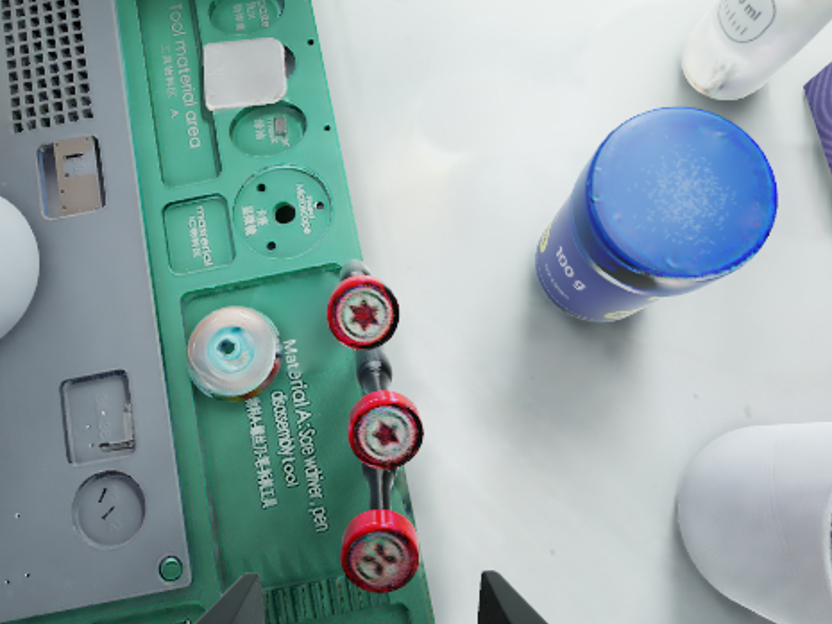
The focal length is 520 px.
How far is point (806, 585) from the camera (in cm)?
16.2
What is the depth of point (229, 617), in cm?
8.3
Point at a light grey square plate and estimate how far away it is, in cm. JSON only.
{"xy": [251, 61], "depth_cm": 25.2}
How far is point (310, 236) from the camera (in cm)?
24.2
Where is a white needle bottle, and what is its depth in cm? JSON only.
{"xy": [727, 52], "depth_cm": 23.8}
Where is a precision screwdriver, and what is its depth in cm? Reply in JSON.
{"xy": [390, 565], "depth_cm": 12.2}
